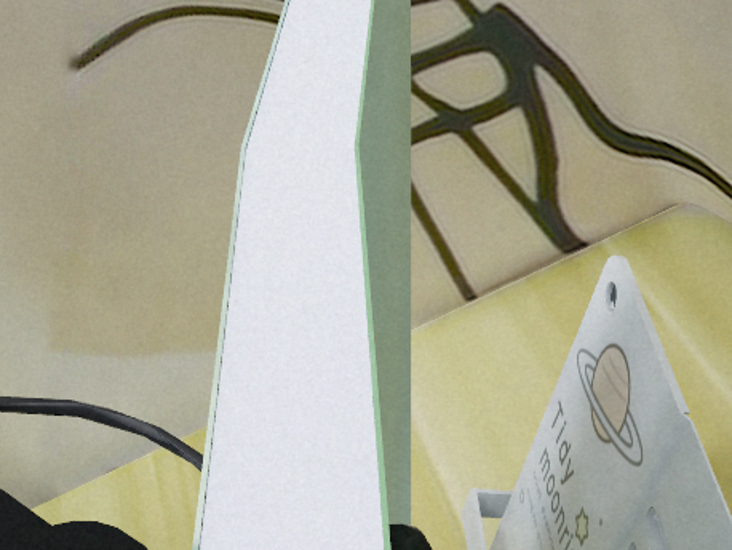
Q: Point (42, 488) nearer to the lens than point (138, 99)?
A: Nope.
Q: Point (422, 48) nearer to the lens than point (119, 464)?
A: Yep.
Q: At what distance from the camera does point (488, 442) appear?
A: 0.532 m.
Q: Depth estimate for point (69, 66), please.
A: 0.488 m.
Q: Range to point (534, 422)?
A: 0.531 m.
